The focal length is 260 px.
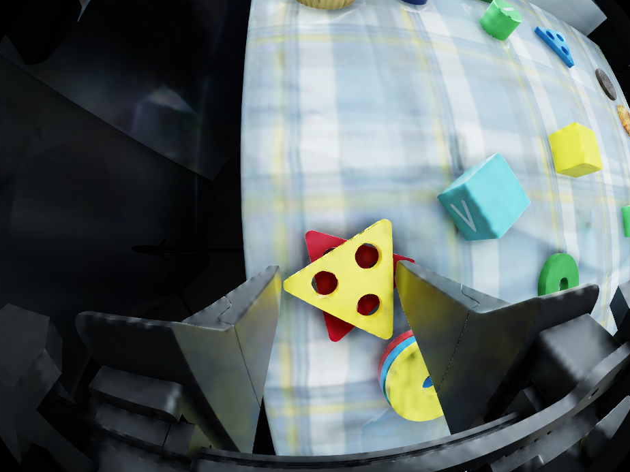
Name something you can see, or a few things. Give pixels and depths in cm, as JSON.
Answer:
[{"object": "turquoise cube", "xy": [470, 197], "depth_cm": 9.8}, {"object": "yellow triangle", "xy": [347, 287], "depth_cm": 10.8}, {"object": "green cylinder", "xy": [502, 20], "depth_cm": 11.2}, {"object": "yellow cube", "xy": [586, 158], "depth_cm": 9.6}]

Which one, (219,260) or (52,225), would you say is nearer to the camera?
(52,225)

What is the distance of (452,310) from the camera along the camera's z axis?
0.07 m

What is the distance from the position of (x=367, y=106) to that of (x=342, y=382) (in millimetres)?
149

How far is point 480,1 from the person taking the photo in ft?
0.45

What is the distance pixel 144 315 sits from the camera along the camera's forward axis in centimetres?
86.4

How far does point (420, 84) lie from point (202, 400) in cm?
17.6

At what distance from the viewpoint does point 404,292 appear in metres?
0.10

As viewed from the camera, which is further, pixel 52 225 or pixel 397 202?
pixel 52 225

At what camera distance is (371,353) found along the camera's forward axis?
12.1cm

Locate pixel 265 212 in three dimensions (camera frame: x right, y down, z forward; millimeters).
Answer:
(-24, -12, 126)

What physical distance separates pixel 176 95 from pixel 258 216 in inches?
20.79

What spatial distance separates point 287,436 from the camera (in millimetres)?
118

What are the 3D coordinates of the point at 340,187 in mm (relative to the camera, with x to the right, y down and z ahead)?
(13, -24, 127)

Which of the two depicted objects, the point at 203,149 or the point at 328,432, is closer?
the point at 328,432

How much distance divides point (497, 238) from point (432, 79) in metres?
0.11

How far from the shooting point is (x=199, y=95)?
52.0cm

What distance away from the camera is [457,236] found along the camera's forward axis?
125 millimetres
